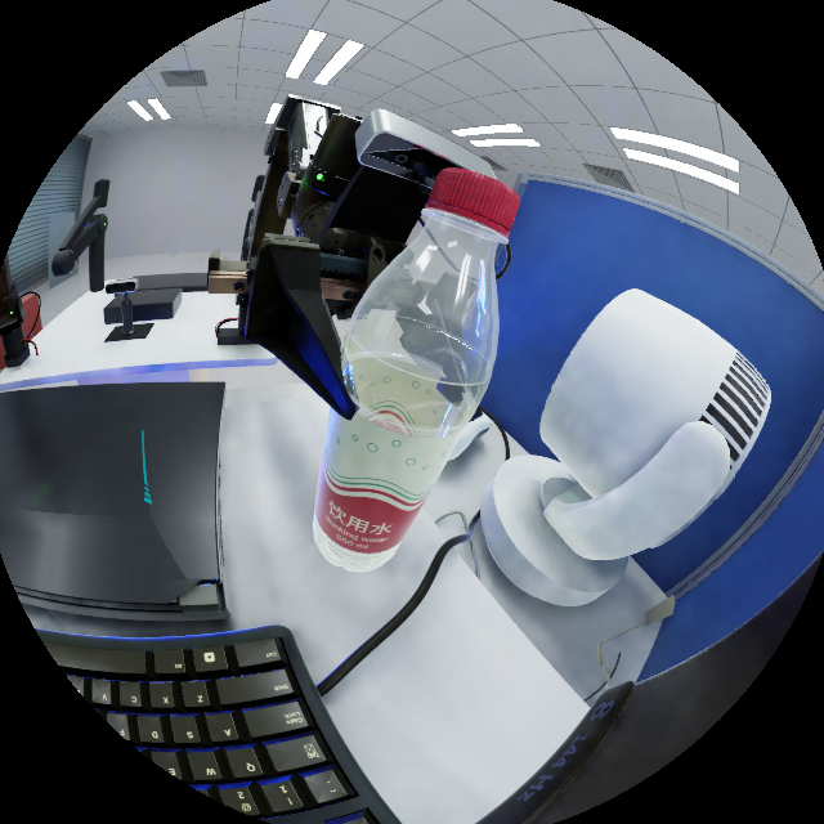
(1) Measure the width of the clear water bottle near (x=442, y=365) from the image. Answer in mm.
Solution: 53
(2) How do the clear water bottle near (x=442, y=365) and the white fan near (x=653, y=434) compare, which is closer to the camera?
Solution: clear water bottle
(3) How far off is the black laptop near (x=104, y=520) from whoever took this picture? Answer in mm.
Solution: 106
